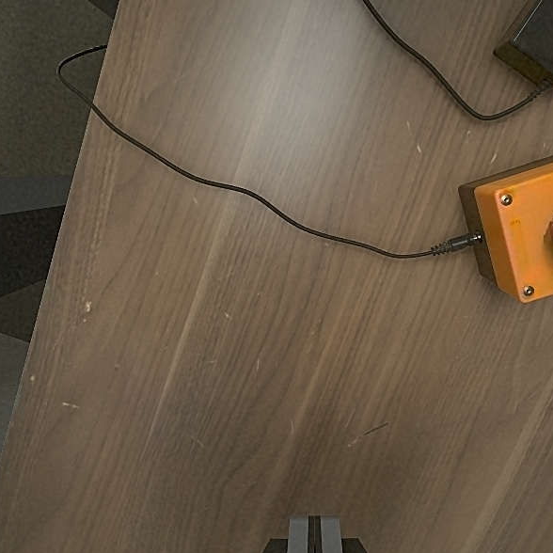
13 centimetres: is the spot at pixel (134, 7) farther than that from the camera? Yes.
How far do you reckon the spot at pixel (209, 59) is from the spot at pixel (150, 33)? (in centimeters) Tell me briefly. Close to 4.3 centimetres.
Estimate the camera's range to the spot at pixel (150, 33). (in centimeters) Tell me briefly. Roughly 28.2 centimetres from the viewpoint.
the spot at pixel (545, 117) further than 10 centimetres from cam Yes.
Which one's nearer, the spot at pixel (209, 59) or the spot at pixel (48, 96)? Tell me briefly. The spot at pixel (209, 59) is nearer the lens.
Estimate the distance from the camera to the spot at pixel (95, 135). (in centimeters) Tell me briefly. Around 30.3 centimetres.
